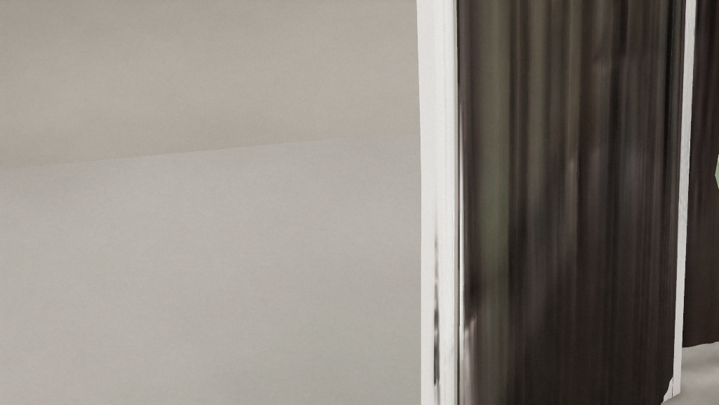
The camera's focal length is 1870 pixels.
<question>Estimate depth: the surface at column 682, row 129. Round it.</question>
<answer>2.1 m.</answer>
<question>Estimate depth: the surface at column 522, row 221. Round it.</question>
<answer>1.8 m.</answer>
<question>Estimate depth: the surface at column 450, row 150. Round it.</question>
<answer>1.7 m.</answer>
